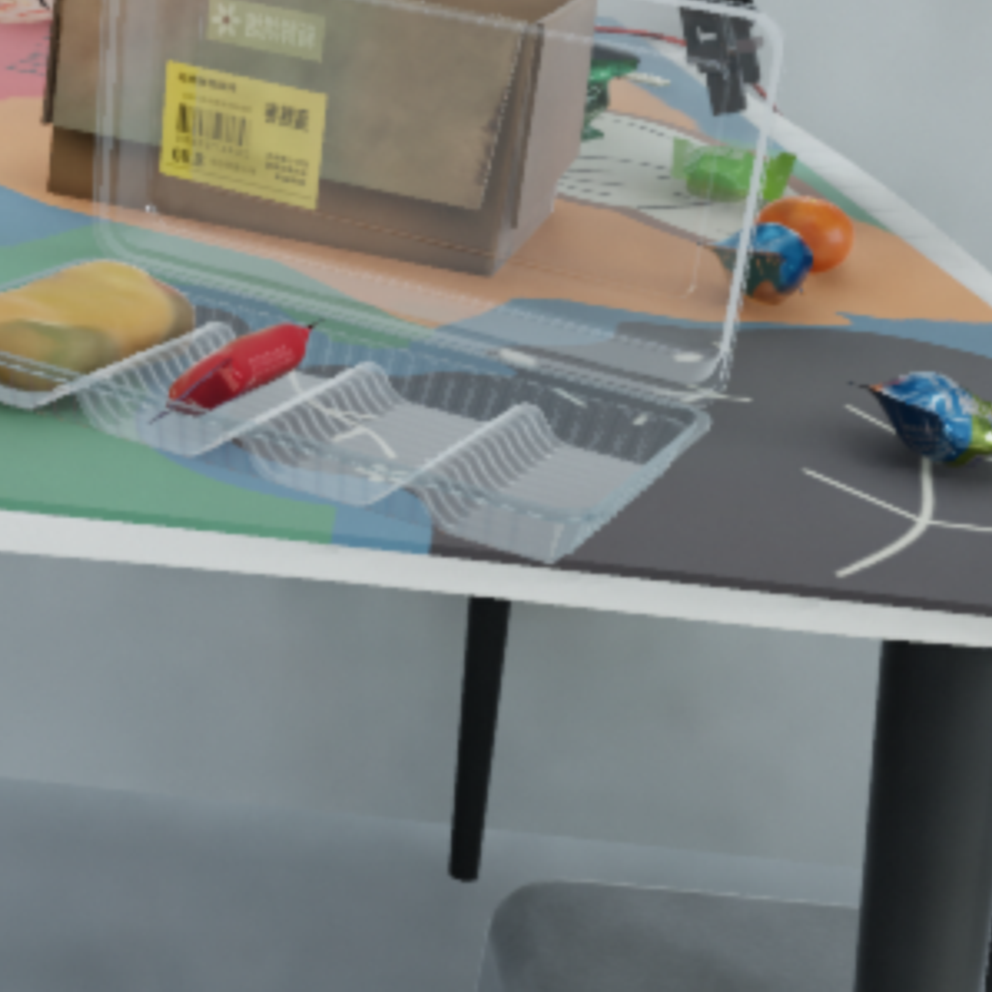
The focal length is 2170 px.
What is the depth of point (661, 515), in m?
0.612
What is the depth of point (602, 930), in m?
1.303
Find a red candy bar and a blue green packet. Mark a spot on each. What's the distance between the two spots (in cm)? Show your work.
Red candy bar: pixel (277, 353), depth ≈ 64.5 cm
Blue green packet: pixel (957, 442), depth ≈ 66.6 cm
Gap in the image plane ≈ 21.1 cm
Depth gap = 66.6 - 64.5 = 2.1 cm
Straight-line distance = sqrt(gap in the image plane^2 + depth gap^2) = sqrt(21.1^2 + 2.1^2) = 21.2 cm
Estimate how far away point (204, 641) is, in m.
1.881
